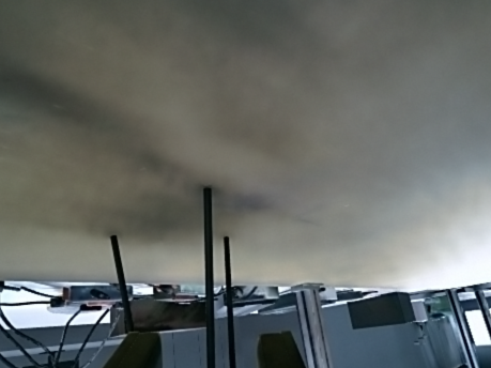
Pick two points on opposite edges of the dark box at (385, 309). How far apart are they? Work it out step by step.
Real size ≈ 29.7 cm
Edge pixels: (349, 317), (411, 305)
Size in the image = √((411 − 349)² + (317 − 305)²) = 63 px
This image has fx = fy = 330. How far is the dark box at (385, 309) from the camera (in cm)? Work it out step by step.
Distance from the camera = focal length × real size / size in the image = 330 × 29.7 / 63 = 155.6 cm
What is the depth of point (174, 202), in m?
0.23
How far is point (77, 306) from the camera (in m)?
0.57
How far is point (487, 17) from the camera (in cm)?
11.6
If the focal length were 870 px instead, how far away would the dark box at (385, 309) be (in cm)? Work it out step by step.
Distance from the camera = focal length × real size / size in the image = 870 × 29.7 / 63 = 410.1 cm
